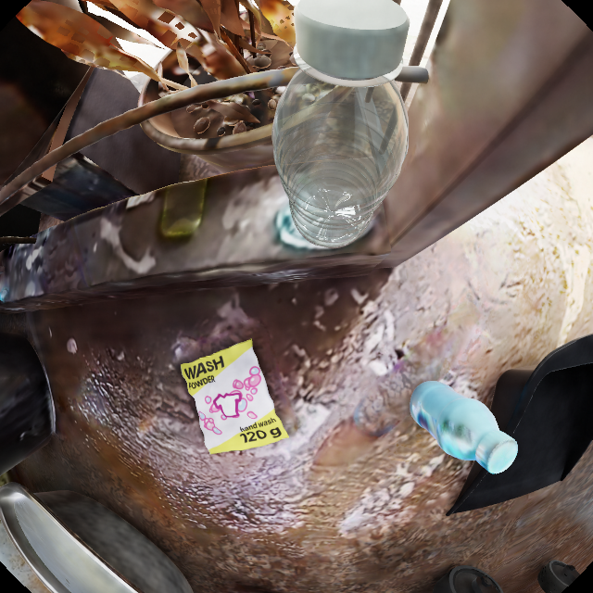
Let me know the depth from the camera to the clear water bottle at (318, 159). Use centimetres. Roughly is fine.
8
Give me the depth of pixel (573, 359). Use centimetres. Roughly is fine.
19
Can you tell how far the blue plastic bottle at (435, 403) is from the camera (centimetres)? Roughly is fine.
24
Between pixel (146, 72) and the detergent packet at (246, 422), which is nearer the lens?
pixel (146, 72)
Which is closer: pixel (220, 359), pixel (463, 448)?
pixel (463, 448)
